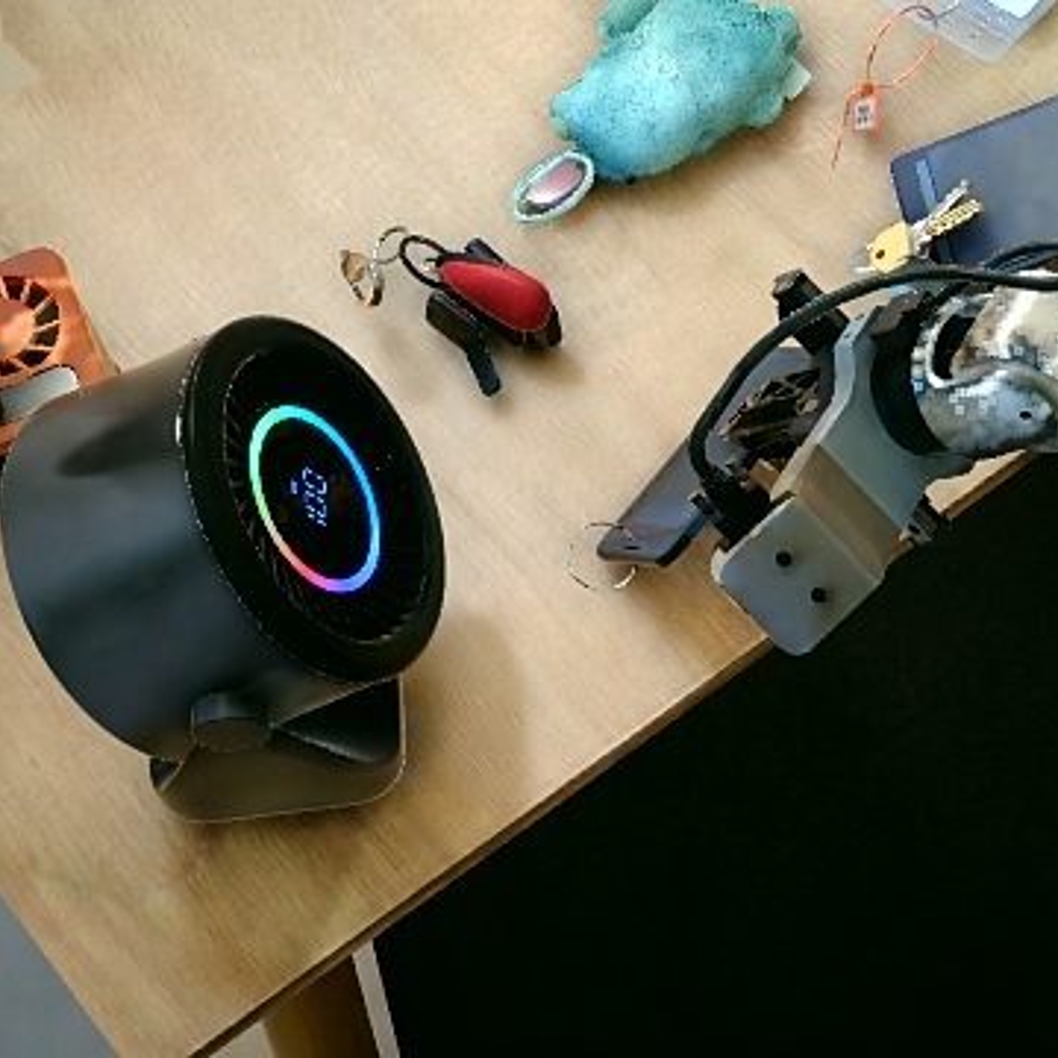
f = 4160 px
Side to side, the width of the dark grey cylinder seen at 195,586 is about 0.16 m.
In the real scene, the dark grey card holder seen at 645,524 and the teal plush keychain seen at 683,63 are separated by 0.21 m, point to point.
